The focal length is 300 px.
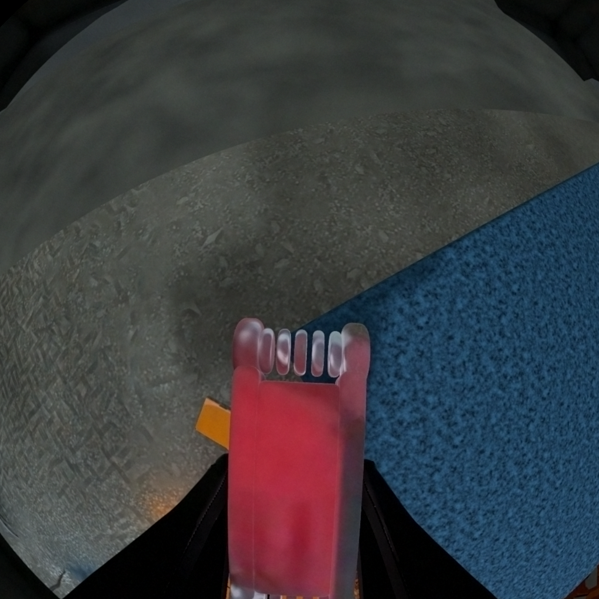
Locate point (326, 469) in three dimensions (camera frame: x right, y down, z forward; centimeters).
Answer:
(0.7, 4.8, 7.7)

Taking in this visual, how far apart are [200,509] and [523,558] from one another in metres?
0.203

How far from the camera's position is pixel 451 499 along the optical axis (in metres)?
0.118

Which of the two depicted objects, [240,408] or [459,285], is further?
[459,285]

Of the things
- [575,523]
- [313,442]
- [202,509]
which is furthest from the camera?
[575,523]

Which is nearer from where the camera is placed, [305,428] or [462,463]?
[305,428]

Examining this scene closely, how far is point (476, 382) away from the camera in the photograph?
0.430 feet

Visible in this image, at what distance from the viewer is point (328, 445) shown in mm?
79

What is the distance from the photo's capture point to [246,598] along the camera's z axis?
60 mm

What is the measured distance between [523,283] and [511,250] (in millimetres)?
21

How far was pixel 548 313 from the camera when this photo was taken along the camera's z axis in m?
0.136

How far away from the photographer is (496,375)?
13.1 cm

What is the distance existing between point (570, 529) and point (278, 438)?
22.1 cm

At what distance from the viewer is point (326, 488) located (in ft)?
0.245

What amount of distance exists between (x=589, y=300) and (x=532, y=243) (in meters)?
0.061

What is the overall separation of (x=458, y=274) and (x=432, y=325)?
32mm

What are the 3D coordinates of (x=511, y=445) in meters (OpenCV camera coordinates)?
(0.115, 0.076, 0.121)

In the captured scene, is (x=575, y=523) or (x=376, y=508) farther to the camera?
(x=575, y=523)

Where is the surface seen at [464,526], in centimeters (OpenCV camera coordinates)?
(8.8, 12.1, 11.3)

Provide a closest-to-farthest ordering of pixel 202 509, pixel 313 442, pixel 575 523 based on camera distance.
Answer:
pixel 202 509
pixel 313 442
pixel 575 523

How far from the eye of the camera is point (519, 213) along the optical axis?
0.151m

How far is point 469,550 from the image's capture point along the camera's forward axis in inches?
4.25

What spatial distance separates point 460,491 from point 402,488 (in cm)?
3.4
